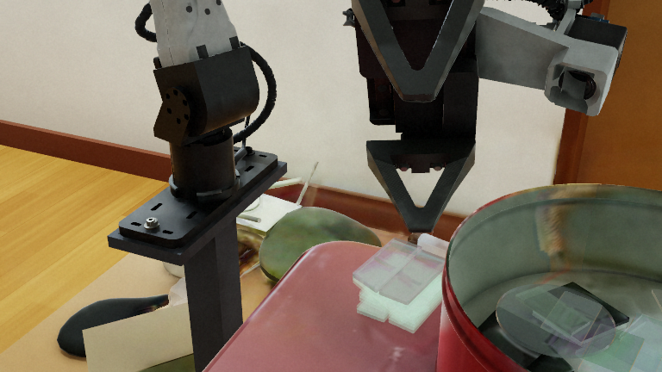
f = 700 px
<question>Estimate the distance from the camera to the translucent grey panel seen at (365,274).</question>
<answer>1.8 ft.</answer>
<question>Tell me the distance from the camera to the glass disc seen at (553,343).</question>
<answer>1.6 ft.</answer>
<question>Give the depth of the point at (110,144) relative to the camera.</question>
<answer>6.6 ft.</answer>
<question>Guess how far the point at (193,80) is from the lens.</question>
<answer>2.0 ft.</answer>
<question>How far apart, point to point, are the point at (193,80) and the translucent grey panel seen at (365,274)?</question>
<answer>0.7 ft.</answer>
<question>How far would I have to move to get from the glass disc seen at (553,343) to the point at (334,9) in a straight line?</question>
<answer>4.0 ft.</answer>
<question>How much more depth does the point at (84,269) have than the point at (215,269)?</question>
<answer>2.8 ft.</answer>
